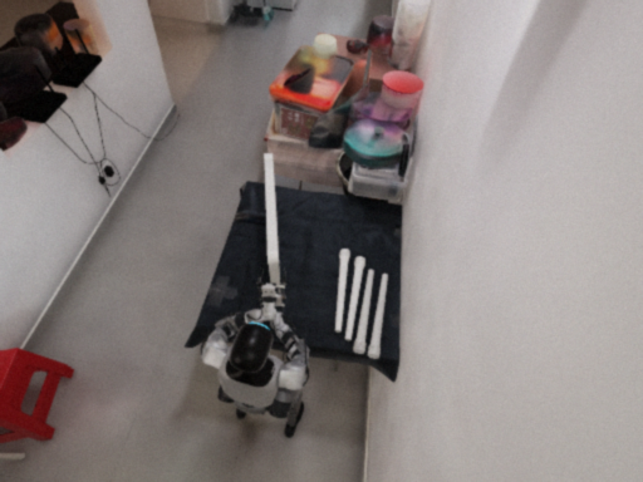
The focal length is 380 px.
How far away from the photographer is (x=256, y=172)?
10.949 ft

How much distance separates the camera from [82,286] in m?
2.568

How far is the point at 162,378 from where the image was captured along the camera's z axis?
227.2cm

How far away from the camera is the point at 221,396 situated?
5.322 feet

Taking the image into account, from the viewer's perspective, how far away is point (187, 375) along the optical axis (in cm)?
229.3

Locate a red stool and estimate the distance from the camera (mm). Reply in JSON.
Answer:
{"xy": [21, 419], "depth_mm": 1833}

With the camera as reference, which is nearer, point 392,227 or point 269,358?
point 269,358

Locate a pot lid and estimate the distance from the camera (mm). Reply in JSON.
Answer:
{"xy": [384, 137], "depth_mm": 2037}

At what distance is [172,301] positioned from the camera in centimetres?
256.2

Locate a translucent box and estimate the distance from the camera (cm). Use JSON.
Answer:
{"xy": [368, 186], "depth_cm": 199.5}

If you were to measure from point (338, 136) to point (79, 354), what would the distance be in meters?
2.057

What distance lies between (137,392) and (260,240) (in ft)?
3.869

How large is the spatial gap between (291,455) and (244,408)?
0.763 meters

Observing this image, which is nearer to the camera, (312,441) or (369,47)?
(312,441)

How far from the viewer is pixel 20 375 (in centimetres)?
184.1

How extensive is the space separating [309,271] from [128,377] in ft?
4.303

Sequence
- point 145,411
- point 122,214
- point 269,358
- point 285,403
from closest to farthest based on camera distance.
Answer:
1. point 269,358
2. point 285,403
3. point 145,411
4. point 122,214

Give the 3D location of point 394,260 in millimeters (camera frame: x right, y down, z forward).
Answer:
(381, 101, 1982)

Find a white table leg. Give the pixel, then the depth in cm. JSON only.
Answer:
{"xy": [376, 347], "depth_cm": 165.1}

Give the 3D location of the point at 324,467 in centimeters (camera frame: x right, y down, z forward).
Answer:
(1.7, 123.1, 207.7)

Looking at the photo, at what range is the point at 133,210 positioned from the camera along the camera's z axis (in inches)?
117.32
